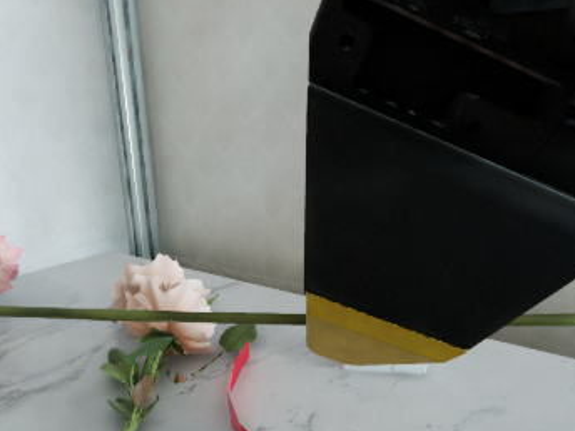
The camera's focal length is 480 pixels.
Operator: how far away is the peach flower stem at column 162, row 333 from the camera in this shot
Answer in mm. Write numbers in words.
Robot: three hundred forty-three millimetres
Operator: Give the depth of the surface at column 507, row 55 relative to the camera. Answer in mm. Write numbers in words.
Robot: seventy-nine millimetres
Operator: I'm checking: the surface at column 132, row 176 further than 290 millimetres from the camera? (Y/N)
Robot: Y
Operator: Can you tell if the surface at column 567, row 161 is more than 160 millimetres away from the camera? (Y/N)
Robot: N
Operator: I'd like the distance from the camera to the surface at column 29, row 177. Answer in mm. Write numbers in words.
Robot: five hundred sixty-three millimetres
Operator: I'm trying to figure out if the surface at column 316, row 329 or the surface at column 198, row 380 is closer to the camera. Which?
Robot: the surface at column 316, row 329
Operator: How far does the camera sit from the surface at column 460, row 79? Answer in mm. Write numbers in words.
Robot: eighty-eight millimetres
